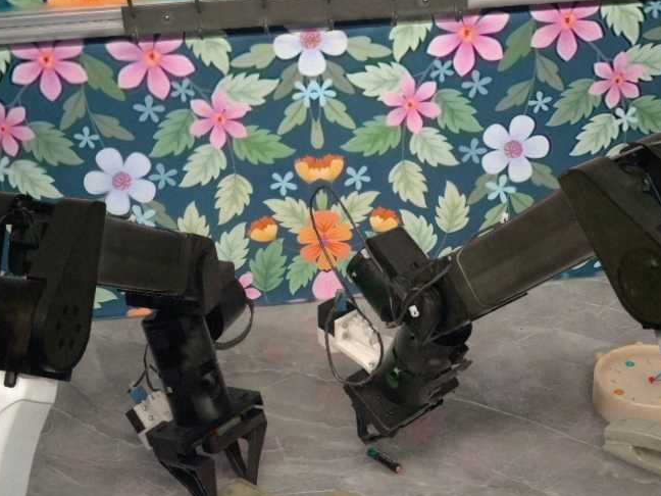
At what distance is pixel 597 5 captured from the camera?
1.347 m

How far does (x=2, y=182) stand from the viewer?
4.602 feet

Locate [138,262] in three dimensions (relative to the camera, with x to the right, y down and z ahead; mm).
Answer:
(-156, 12, 906)

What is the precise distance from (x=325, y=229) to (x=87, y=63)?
1.197 feet

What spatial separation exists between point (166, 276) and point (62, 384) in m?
0.439

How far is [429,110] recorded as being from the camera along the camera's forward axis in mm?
1399

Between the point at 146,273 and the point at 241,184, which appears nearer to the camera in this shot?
the point at 146,273

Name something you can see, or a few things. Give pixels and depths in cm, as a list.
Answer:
- stapler [643, 444]: 110.5 cm

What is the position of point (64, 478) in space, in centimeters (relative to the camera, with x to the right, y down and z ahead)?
(-27.8, 24.0, 116.6)

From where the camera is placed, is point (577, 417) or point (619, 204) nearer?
point (619, 204)

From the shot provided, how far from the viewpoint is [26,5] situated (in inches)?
51.32

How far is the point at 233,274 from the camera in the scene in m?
1.119

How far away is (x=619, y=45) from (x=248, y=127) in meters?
0.473

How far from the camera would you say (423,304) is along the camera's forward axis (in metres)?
0.917

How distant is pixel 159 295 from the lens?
0.986 metres

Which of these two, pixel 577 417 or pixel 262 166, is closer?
pixel 577 417

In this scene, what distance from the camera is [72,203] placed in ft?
2.595

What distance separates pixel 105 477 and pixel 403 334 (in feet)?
1.245
